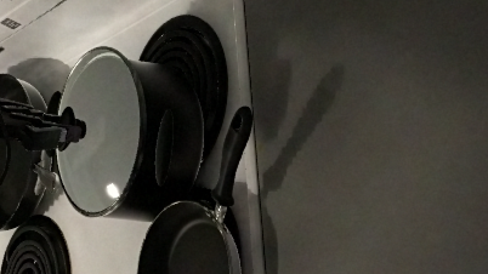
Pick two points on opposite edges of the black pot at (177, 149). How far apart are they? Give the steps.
Actual size ≈ 21.7 cm
Opposite edges: (117, 219), (182, 74)
Size in pixels = √((182 - 117)² + (219 - 74)²) = 159 px
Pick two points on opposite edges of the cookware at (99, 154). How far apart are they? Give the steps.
Actual size ≈ 23.1 cm
Opposite edges: (96, 215), (106, 46)
Size in pixels = √((106 - 96)² + (215 - 46)²) = 169 px
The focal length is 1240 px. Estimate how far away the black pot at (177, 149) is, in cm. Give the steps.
Depth = focal length × actual size / size in pixels = 1240 × 21.7 / 159 = 169.2 cm
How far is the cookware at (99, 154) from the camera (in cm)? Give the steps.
Depth = focal length × actual size / size in pixels = 1240 × 23.1 / 169 = 169.5 cm
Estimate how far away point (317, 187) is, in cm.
149.6
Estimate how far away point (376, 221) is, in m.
1.406
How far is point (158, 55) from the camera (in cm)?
180.8
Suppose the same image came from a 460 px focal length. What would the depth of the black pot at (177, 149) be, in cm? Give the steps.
Depth = focal length × actual size / size in pixels = 460 × 21.7 / 159 = 62.8 cm
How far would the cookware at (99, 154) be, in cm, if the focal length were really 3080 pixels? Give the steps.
Depth = focal length × actual size / size in pixels = 3080 × 23.1 / 169 = 421.0 cm
